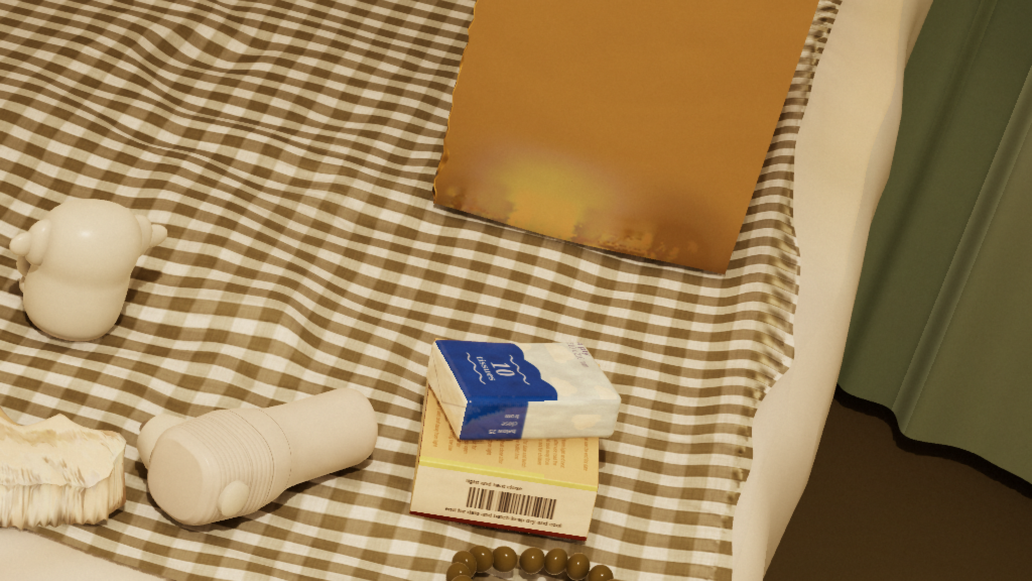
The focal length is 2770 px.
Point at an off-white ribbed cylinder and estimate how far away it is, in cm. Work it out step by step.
Location: (295, 448)
Opposite edges: (253, 408), (266, 504)
Span in the image = √((266 − 253)² + (504 − 408)²) = 97 px
Physical span ≈ 4.0 cm
Depth = focal length × physical span / span in the image = 2770 × 4.0 / 97 = 114.2 cm
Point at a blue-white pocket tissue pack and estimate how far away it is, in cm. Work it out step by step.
Location: (534, 378)
Opposite edges: (432, 390), (615, 390)
Span in the image = 615 − 432 = 183 px
Physical span ≈ 7.9 cm
Depth = focal length × physical span / span in the image = 2770 × 7.9 / 183 = 119.6 cm
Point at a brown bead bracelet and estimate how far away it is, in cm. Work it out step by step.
Location: (558, 556)
Opposite edges: (520, 557), (611, 570)
Span in the image = √((611 − 520)² + (570 − 557)²) = 92 px
Physical span ≈ 3.8 cm
Depth = focal length × physical span / span in the image = 2770 × 3.8 / 92 = 114.4 cm
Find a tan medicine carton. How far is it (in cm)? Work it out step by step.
Location: (527, 498)
Opposite edges: (417, 447), (598, 474)
Span in the image = √((598 − 417)² + (474 − 447)²) = 183 px
Physical span ≈ 7.7 cm
Depth = focal length × physical span / span in the image = 2770 × 7.7 / 183 = 116.6 cm
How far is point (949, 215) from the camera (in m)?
2.441
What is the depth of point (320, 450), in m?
1.153
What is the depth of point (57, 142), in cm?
136.5
